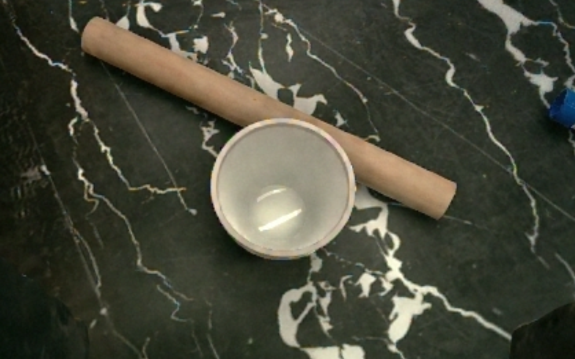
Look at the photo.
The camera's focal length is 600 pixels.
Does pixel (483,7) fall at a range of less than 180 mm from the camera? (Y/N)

N.

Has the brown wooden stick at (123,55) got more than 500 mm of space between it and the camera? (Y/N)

N.

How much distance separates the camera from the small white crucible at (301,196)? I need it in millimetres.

About 223 mm.

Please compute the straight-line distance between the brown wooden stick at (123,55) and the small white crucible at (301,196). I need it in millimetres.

About 86 mm.

